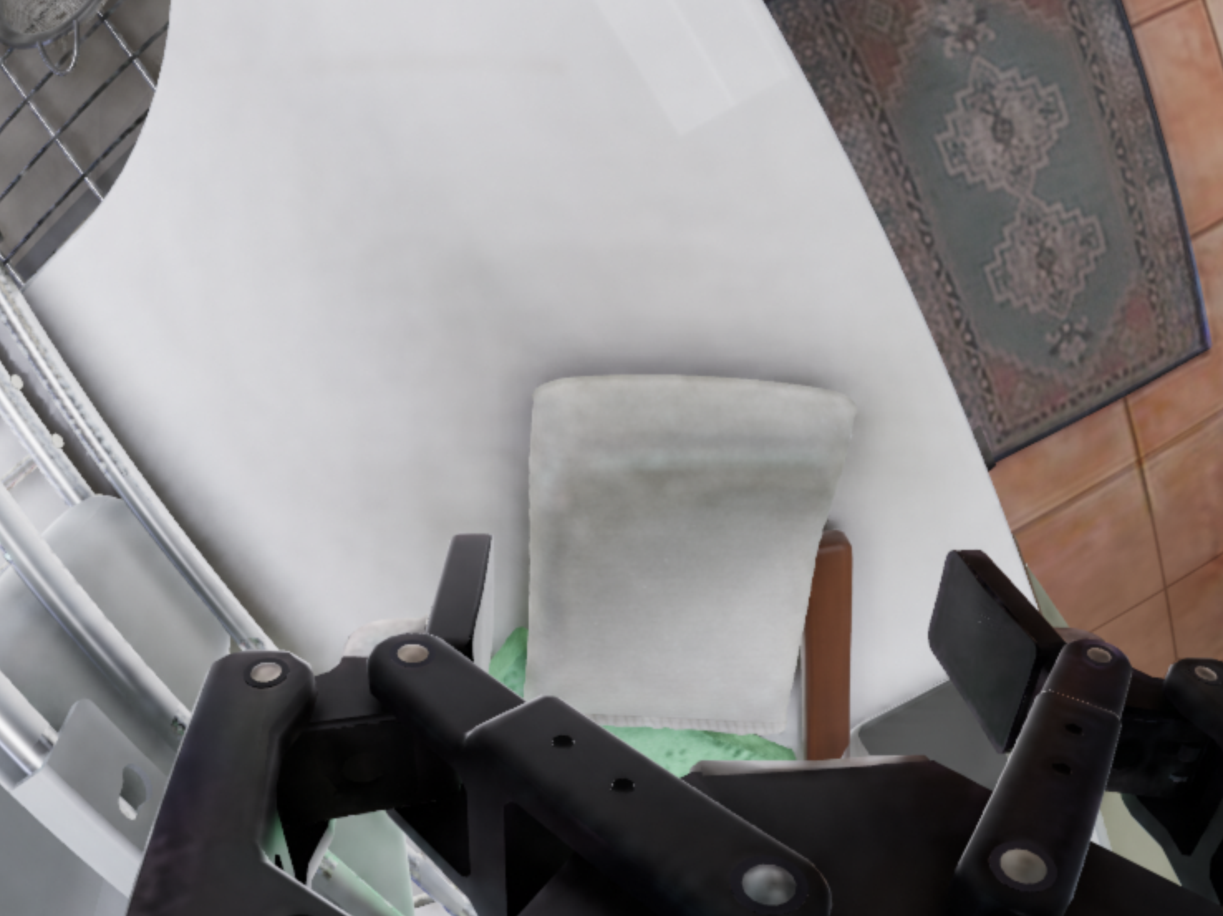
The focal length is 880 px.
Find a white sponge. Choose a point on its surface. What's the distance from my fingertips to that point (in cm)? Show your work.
Where the fingertips would meet: pixel (709, 554), depth ≈ 17.2 cm
White sponge: pixel (650, 472), depth ≈ 19.7 cm
Forward = object depth - fingertip depth = 19.7 - 17.2 = 2.5 cm
Right of the fingertips ≈ -1.1 cm
Down from the fingertips ≈ -1.7 cm
Straight-line distance = √(forward² + right² + down²) = √(2.5² + (-1.1)² + (-1.7)²) = 3.2 cm
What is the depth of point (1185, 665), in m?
0.118
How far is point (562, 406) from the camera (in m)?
0.195
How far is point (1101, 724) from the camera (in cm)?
9.6
